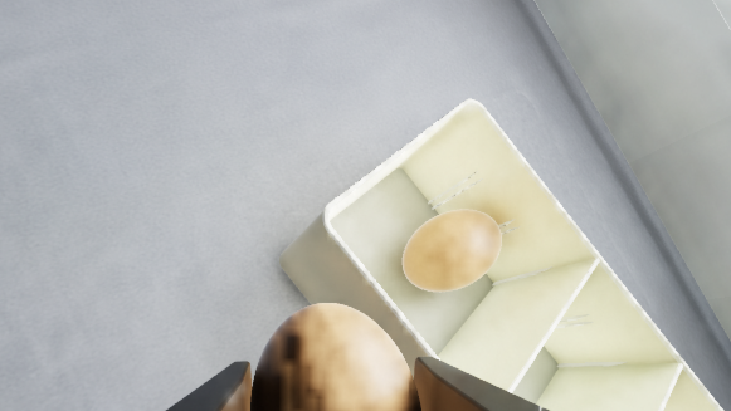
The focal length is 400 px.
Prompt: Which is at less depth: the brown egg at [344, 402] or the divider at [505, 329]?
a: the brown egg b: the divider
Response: a

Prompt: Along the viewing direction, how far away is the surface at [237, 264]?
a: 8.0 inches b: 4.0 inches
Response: a

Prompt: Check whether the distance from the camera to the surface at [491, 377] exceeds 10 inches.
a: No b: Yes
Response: a

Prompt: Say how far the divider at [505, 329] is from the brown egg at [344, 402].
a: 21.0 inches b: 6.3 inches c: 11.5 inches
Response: b

